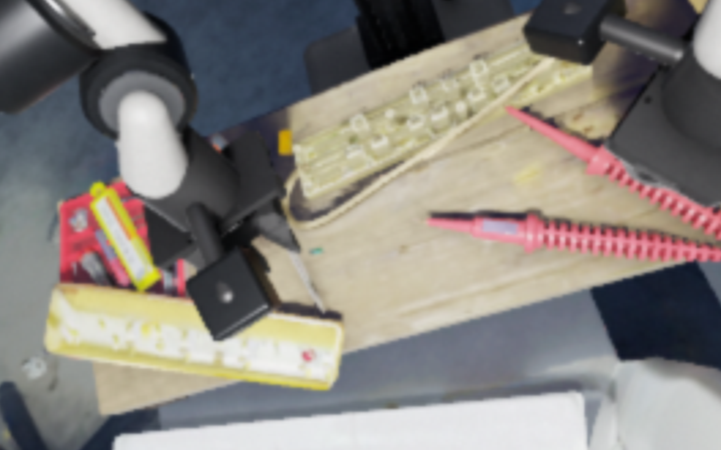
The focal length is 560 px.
Can you estimate how far the red test probe near (610, 165) is from the yellow plastic cover near (151, 320)?
a. 12.6cm
b. 23.2cm
c. 42.6cm
-> c
How much farther off is the yellow plastic cover near (151, 320) than the red test probe near (610, 165)?
a. 2.1cm
b. 9.2cm
c. 4.4cm
-> b
I'm trying to figure out if the point at (247, 227) or the point at (75, 301) is closer to the camera. Which?
a. the point at (247, 227)
b. the point at (75, 301)
-> a
Farther one, the point at (228, 301) or the long white bar near (258, 448)?
a. the point at (228, 301)
b. the long white bar near (258, 448)
-> b
Is the point at (1, 61) at less than 60cm from the camera?
a. No
b. Yes
-> b
Give me the range from the camera to the point at (416, 115).
a. 26.7cm
b. 52.4cm
c. 102.6cm
-> b
